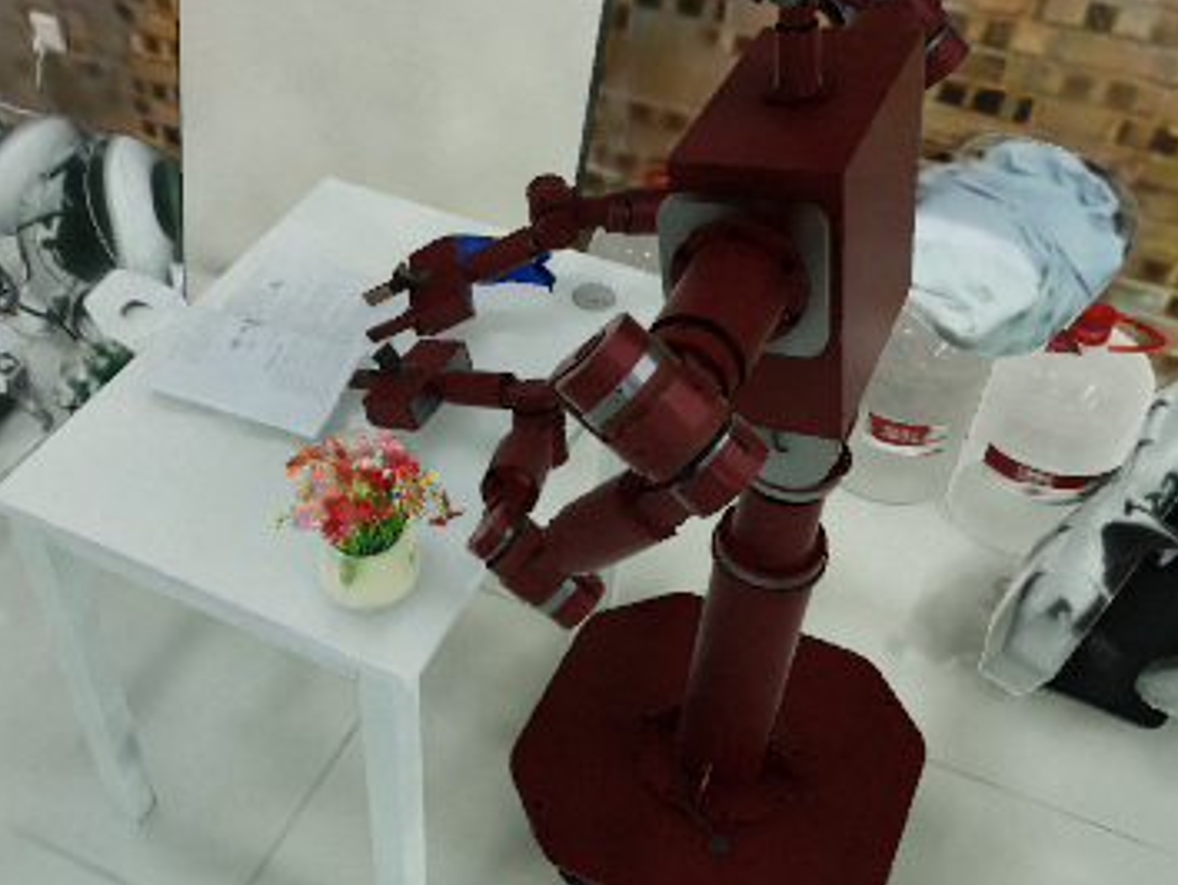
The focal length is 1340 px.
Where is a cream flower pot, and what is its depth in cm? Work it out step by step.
Position in the image: (361, 567)
Edges: (317, 442), (415, 578)
Apparent size = √((415 - 317)² + (578 - 442)²) = 168 px
Physical size ≈ 19.4 cm
Distance from the camera = focal length × physical size / apparent size = 1340 × 19.4 / 168 = 154.7 cm
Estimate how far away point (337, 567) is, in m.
1.520
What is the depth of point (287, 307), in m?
1.934
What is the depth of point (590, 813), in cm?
196.0
